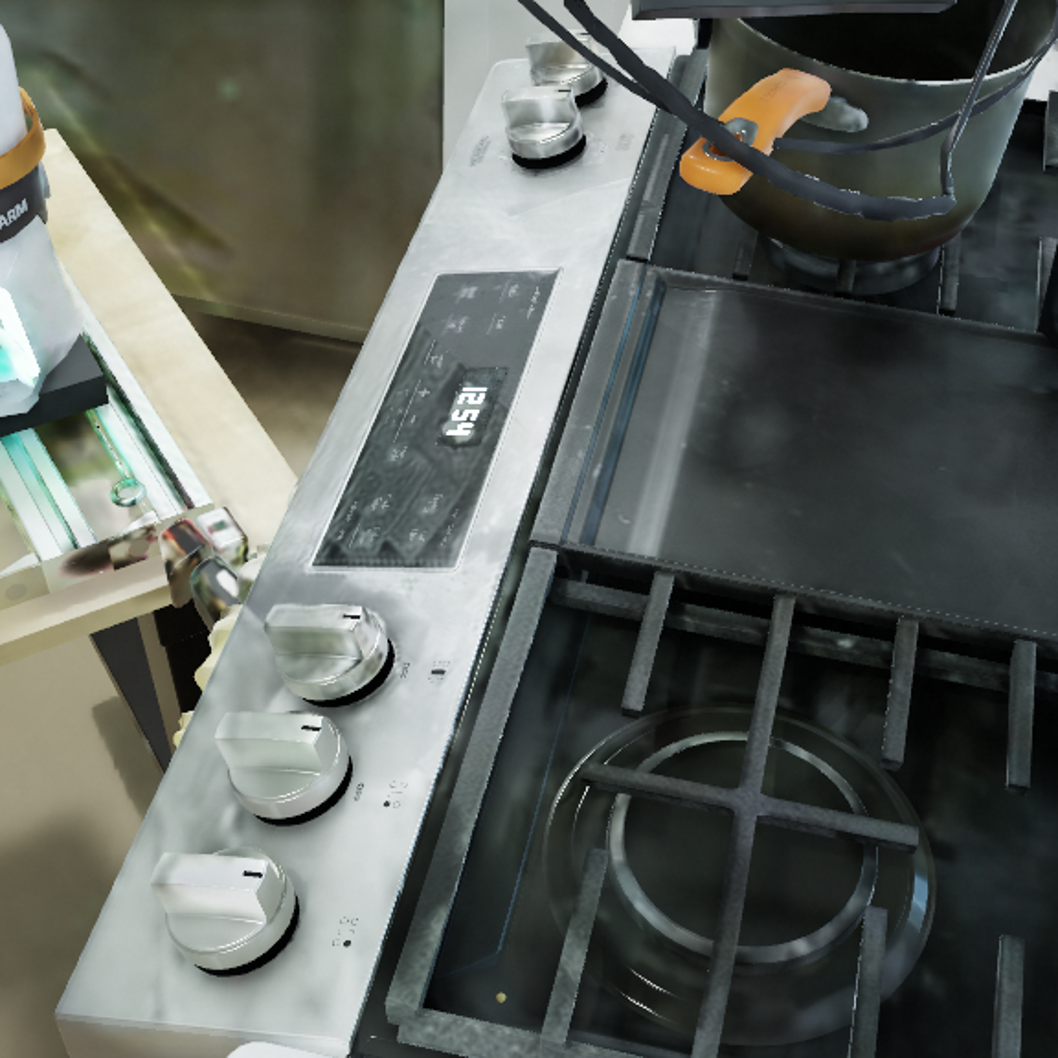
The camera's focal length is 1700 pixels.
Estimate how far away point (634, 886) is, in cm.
74.7
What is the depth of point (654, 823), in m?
0.780
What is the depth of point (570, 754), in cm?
81.4
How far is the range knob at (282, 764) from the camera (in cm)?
76.5
